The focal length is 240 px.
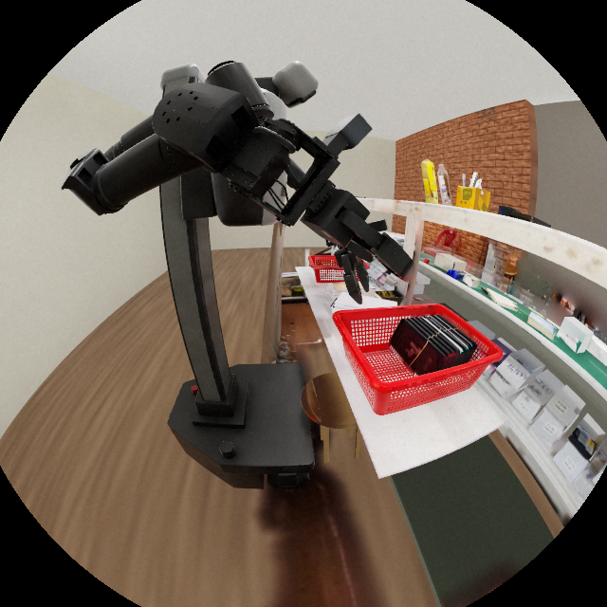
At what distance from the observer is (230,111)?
163 mm

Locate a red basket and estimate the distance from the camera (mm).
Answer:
(382, 406), 347 mm

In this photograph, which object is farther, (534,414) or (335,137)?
(534,414)

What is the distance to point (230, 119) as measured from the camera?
17.1 centimetres

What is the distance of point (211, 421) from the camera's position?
2.606 feet

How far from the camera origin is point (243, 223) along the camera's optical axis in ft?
1.736

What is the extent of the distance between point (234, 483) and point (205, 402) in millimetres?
370

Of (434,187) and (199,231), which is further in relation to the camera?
(434,187)

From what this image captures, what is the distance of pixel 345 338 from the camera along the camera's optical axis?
418 mm

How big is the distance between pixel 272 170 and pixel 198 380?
0.751 m

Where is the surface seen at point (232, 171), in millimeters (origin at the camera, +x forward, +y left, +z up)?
(216, 74, 139)

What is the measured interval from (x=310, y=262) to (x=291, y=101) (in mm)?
623

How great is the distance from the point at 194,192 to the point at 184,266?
20.3cm

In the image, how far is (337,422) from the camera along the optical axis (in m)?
0.717

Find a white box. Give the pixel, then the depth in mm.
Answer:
(569, 330), 250 mm

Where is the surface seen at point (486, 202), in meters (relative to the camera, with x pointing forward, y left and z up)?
(0.604, -0.639, 0.354)

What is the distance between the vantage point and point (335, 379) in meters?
0.909

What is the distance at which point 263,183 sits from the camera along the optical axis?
9.12 inches

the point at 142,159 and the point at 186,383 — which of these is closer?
the point at 142,159
